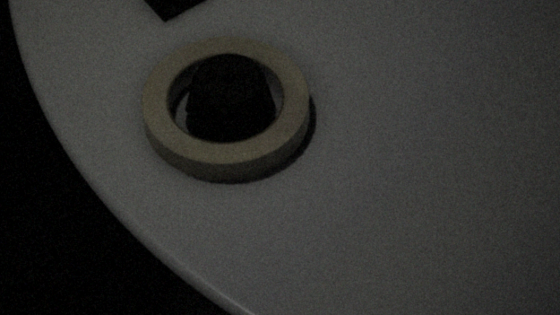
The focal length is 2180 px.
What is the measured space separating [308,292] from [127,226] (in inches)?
5.17

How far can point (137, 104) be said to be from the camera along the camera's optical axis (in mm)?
1489

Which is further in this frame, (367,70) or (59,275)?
(59,275)

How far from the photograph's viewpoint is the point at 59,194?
9.201 ft

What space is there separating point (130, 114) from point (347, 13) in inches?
6.89

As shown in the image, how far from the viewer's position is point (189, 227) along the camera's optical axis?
142.1cm

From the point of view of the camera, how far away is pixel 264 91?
1452 millimetres

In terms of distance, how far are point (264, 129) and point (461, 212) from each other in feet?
0.47

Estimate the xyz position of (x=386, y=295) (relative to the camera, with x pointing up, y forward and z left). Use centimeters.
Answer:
(-8.8, 138.4, -6.8)

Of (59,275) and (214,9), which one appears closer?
(214,9)

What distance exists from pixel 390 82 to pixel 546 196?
142 millimetres

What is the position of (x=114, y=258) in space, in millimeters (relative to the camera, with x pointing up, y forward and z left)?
(-126, 2738, 209)

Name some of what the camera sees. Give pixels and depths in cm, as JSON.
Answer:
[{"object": "cream white masking tape", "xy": [236, 160], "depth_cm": 143.3}]

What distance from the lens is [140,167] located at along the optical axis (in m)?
1.45

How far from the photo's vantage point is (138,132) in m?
1.47

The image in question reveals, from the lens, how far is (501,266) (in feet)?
4.58

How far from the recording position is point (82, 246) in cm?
275.1

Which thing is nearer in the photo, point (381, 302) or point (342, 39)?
point (381, 302)
